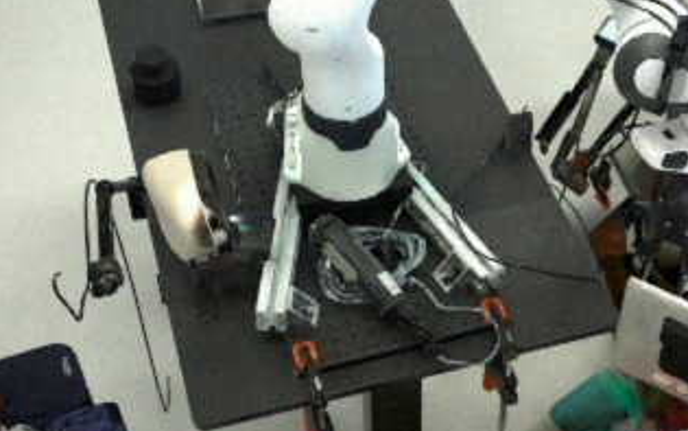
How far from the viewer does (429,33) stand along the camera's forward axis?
213.6 cm

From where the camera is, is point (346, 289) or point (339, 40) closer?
point (339, 40)

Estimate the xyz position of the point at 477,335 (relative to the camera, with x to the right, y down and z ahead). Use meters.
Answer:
(0.183, 0.165, 1.666)

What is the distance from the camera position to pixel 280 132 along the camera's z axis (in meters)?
1.859

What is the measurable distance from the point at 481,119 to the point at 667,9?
27.87 inches

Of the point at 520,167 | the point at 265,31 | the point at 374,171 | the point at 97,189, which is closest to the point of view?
the point at 97,189

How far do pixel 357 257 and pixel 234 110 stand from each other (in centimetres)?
42.3

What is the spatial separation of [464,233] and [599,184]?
0.932 feet

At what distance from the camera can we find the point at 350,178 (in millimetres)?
1735

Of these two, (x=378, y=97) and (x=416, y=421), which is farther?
(x=416, y=421)

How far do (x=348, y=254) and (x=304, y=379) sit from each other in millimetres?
183

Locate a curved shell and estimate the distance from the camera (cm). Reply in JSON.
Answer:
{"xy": [188, 191], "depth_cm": 165.4}

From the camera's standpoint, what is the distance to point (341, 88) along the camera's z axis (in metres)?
1.624

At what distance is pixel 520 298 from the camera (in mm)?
1709

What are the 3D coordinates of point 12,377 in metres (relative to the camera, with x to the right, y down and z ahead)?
(-0.481, 0.236, 1.843)

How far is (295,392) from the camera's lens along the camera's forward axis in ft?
5.289

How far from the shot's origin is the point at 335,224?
67.47 inches

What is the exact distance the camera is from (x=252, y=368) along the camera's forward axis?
1643 mm
